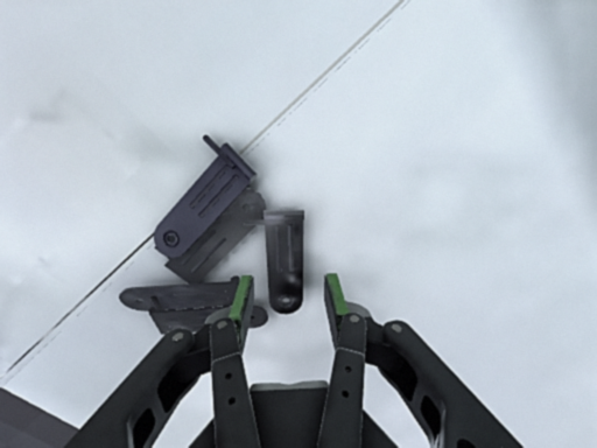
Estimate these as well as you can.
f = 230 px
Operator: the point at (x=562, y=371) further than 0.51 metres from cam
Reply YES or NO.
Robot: NO.
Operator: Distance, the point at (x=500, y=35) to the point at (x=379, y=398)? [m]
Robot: 0.336
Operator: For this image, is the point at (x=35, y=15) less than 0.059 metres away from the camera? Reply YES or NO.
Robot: NO.
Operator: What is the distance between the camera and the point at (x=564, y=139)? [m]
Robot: 0.174
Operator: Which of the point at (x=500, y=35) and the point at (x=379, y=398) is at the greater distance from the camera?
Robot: point at (x=379, y=398)
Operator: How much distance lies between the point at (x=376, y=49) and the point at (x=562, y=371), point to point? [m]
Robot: 0.381
